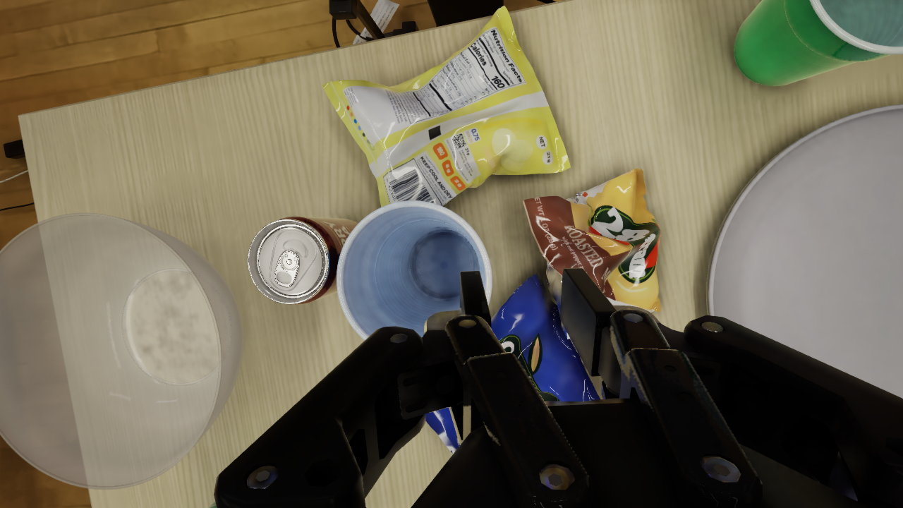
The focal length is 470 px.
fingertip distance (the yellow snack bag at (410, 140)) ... 192 millimetres
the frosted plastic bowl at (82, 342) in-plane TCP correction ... left by 337 millimetres and down by 140 millimetres
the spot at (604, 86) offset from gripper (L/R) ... right by 105 millimetres
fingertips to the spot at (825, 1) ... 336 millimetres
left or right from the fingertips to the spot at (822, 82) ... right
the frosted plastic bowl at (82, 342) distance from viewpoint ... 407 millimetres
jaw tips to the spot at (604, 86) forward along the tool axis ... 226 millimetres
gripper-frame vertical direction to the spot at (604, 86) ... up
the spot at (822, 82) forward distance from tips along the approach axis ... 200 millimetres
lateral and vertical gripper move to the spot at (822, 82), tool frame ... right by 260 millimetres and up by 73 millimetres
